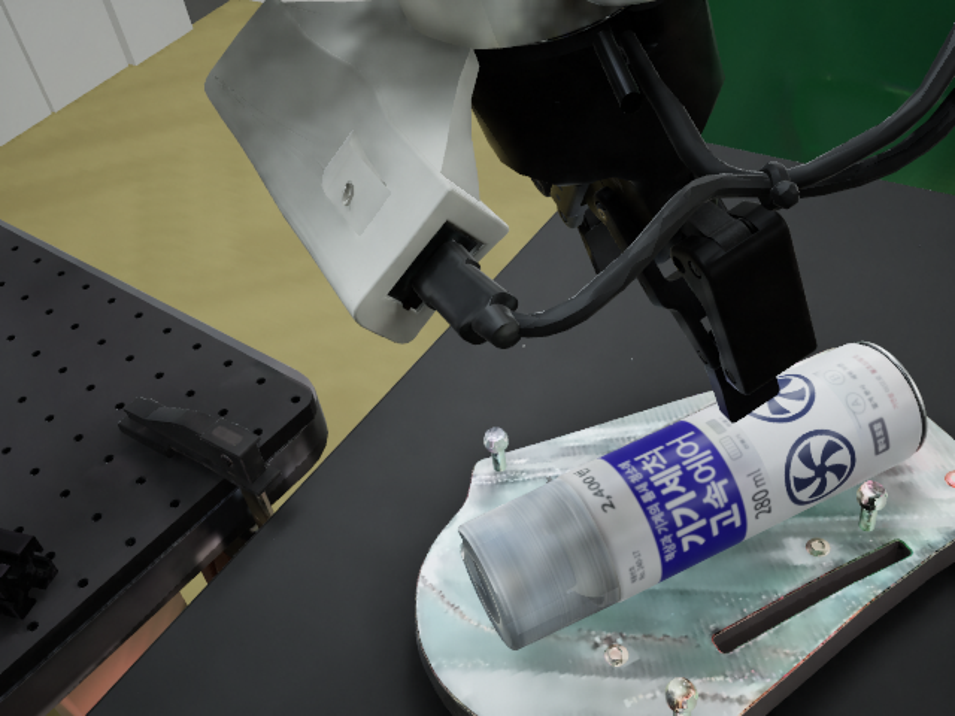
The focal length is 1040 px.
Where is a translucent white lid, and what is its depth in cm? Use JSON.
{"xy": [539, 539], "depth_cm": 42.6}
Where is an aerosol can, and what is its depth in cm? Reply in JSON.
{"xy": [649, 533], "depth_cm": 43.1}
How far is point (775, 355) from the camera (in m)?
0.312
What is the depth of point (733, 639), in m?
0.458
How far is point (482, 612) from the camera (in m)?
0.472
